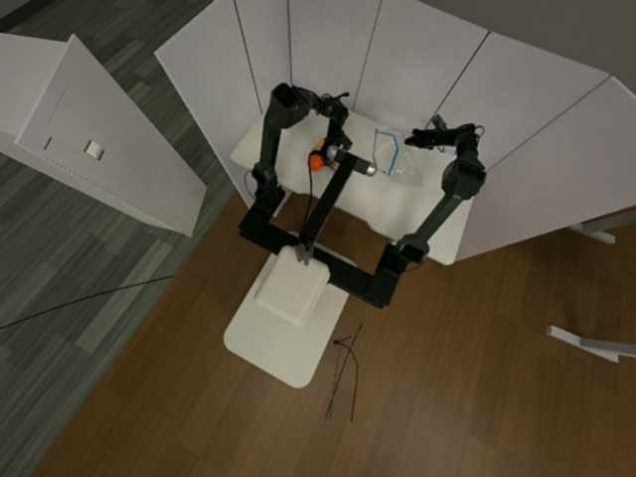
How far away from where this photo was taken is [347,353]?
1.479m

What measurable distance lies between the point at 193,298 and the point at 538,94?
7.024ft

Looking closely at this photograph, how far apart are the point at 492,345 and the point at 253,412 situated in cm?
176.5

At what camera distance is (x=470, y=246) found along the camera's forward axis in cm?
140.9

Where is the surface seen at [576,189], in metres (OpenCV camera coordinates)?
(1.039, -0.197, 0.830)

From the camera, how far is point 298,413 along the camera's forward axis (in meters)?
1.359

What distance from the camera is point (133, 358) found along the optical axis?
4.598 ft

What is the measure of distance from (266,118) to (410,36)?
701mm

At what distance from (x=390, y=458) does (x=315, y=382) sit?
640 mm

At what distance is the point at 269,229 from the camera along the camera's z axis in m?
0.908

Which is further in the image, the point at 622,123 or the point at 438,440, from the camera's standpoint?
the point at 438,440

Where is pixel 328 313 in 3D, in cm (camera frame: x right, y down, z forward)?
(5.2, 37.7, 104.1)

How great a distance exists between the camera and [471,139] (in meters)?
0.659

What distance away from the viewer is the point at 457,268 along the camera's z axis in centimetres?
170.7

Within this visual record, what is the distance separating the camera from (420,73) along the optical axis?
0.882m

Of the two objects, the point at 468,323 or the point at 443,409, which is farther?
the point at 468,323

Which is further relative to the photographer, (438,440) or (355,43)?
(438,440)
